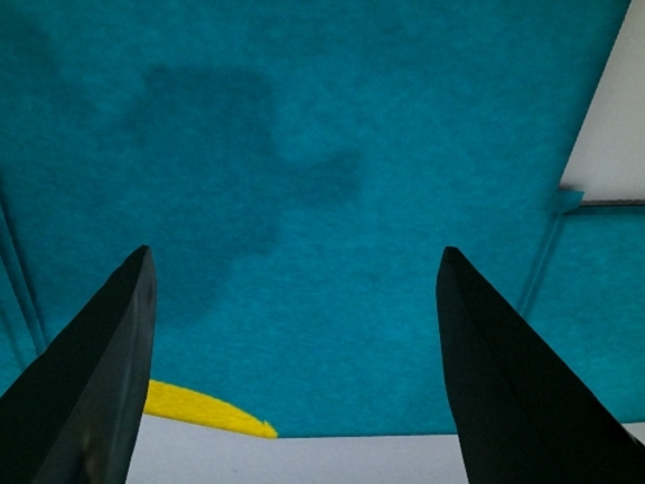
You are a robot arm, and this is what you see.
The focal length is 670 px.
Question: Could you tell me how far apart pixel column 57, row 104 and pixel column 623, row 365 really are?
Answer: 196 mm

Question: Could you tell me how far apart pixel column 222, row 403 and pixel column 2, row 416 really are?
Answer: 199 mm

Question: Could you tell me how far apart pixel column 342, row 399 and pixel column 141, row 184 really are?
Answer: 119 mm

